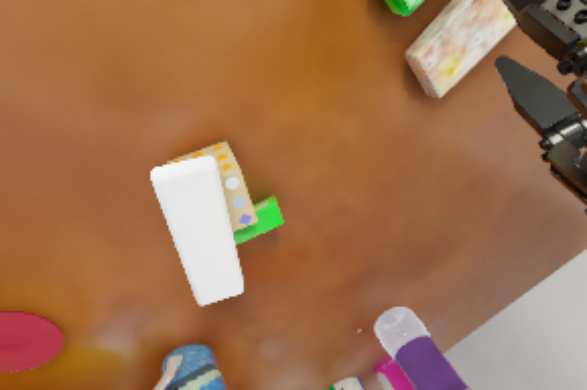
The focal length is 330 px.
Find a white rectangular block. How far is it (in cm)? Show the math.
Position in the image: (196, 220)
Edges: (172, 238), (229, 223)
Size in pixels = √((229 − 172)² + (238 − 223)²) = 59 px
True size ≈ 4.1 cm
Depth = focal length × true size ÷ size in pixels = 330 × 4.1 ÷ 59 = 22.9 cm
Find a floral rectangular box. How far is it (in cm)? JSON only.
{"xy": [435, 49], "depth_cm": 26.7}
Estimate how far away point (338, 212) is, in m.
0.36
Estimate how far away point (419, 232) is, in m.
0.42
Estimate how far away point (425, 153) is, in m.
0.35
